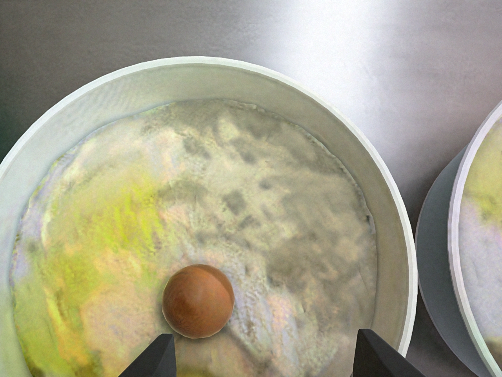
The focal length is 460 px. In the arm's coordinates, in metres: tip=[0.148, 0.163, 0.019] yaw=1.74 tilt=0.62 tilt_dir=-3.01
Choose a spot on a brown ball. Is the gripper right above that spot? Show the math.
Brown ball: at (185, 302)
Going straight down, the gripper lands at: (255, 323)
Gap right in the image ≈ -0.025 m
Gap up in the image ≈ 0.009 m
Image right, in the arm's axes = (cos(yaw), sin(yaw)) = (cos(1.74), sin(1.74)) = (-0.168, 0.986)
Image up, in the arm's axes = (-sin(yaw), cos(yaw)) = (-0.986, -0.168)
Move = gap right · image right + gap up · image up = -0.025 · (-0.168, 0.986) + 0.009 · (-0.986, -0.168) = (-0.005, -0.026) m
Goal = tip + move = (0.148, 0.163) + (-0.005, -0.026) = (0.143, 0.137) m
Distance to move = √((-0.005)² + (-0.026)²) = 0.026 m
Lined up (within 0.02 m)? 0.026 ≥ 0.02, so no
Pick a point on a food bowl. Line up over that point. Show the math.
Food bowl: at (428, 244)
Going straight down, the gripper lands at: (255, 323)
Gap right in the image ≈ 0.078 m
Gap up in the image ≈ 0.033 m
Image right, in the arm's axes = (cos(yaw), sin(yaw)) = (cos(1.74), sin(1.74)) = (-0.168, 0.986)
Image up, in the arm's axes = (-sin(yaw), cos(yaw)) = (-0.986, -0.168)
Move = gap right · image right + gap up · image up = 0.078 · (-0.168, 0.986) + 0.033 · (-0.986, -0.168) = (-0.046, 0.071) m
Goal = tip + move = (0.148, 0.163) + (-0.046, 0.071) = (0.102, 0.234) m
Distance to move = √((-0.046)² + 0.071²) = 0.085 m
Lined up before the move (within 0.02 m)? 0.085 ≥ 0.02, so no
